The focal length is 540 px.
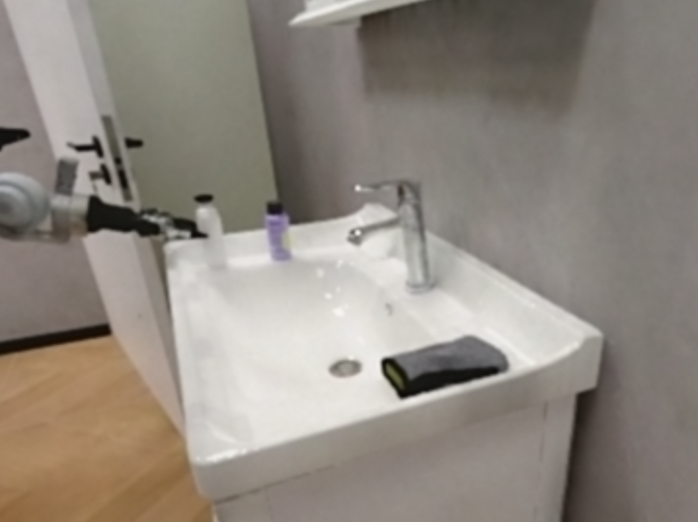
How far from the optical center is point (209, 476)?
50.2 cm

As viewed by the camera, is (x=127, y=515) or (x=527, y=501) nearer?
(x=527, y=501)

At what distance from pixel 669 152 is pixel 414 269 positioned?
50.4 centimetres

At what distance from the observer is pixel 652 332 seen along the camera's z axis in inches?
21.10

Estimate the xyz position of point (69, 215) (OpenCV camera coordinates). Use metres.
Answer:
(-0.456, -0.059, 1.041)

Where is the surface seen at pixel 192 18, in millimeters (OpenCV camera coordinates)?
(-580, -938, 2528)

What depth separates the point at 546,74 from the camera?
67.0 cm

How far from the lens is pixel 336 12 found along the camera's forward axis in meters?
0.971

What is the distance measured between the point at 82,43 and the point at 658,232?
4.446 feet

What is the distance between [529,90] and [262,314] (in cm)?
65.7

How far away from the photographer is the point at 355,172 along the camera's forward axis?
1.494m

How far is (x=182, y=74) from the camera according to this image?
2.569 meters

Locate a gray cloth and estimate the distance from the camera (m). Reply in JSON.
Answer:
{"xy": [457, 353], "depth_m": 0.658}

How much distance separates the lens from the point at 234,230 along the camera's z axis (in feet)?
9.155

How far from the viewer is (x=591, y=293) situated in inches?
24.71

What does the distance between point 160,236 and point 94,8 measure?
5.672ft
